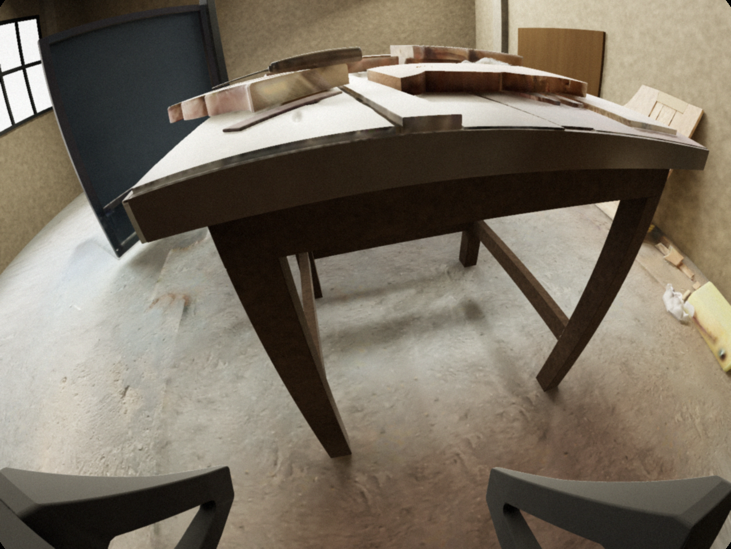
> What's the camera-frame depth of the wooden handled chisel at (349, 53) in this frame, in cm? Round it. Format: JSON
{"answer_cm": 35}
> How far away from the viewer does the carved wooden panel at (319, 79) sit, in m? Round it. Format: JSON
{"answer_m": 0.37}
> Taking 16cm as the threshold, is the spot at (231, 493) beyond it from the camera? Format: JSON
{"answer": false}
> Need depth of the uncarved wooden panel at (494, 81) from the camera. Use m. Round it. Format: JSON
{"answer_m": 0.34}
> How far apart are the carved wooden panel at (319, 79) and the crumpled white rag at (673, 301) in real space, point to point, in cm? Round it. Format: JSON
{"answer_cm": 164}
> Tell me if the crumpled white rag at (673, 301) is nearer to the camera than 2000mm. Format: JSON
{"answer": true}
